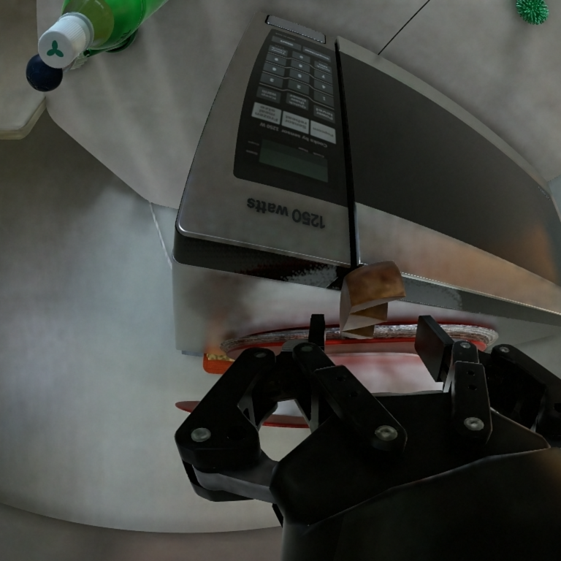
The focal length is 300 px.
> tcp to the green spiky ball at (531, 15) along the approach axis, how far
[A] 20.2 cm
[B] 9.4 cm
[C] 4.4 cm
B
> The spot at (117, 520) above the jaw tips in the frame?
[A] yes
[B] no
B
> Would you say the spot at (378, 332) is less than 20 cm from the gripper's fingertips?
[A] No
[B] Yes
B
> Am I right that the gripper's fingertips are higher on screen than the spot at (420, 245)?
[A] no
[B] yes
A
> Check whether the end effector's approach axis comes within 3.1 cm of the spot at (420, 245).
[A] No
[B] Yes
A
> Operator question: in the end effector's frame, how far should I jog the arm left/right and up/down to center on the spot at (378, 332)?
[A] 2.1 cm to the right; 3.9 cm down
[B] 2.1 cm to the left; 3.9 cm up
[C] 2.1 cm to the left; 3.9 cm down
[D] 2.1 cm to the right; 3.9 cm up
A
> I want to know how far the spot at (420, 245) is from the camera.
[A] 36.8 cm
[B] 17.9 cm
B
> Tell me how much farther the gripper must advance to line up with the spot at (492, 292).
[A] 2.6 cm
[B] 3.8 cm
B
